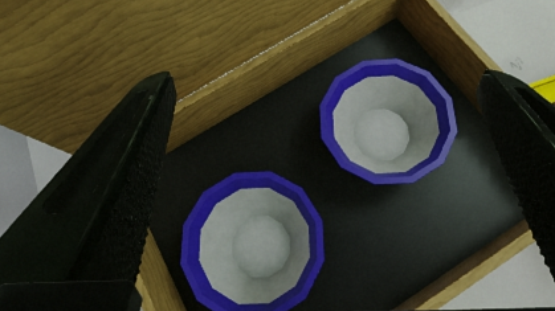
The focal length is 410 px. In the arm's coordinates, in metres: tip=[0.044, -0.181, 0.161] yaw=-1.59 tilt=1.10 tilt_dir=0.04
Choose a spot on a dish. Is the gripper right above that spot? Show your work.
Dish: at (394, 142)
Spot straight below the gripper: (329, 191)
Gap right in the image ≈ 0.045 m
Gap up in the image ≈ 0.031 m
Image right, in the arm's axes = (cos(yaw), sin(yaw)) = (cos(-1.59), sin(-1.59)) = (-0.019, -1.000)
Image up, in the arm's axes = (-sin(yaw), cos(yaw)) = (1.000, -0.019)
Move = gap right · image right + gap up · image up = 0.045 · (-0.019, -1.000) + 0.031 · (1.000, -0.019) = (0.030, -0.046) m
New position = tip + move = (0.044, -0.181) + (0.030, -0.046) = (0.074, -0.227) m
Distance to move = √(0.030² + (-0.046)²) = 0.055 m
Lined up (within 0.02 m)? 0.055 ≥ 0.02, so no
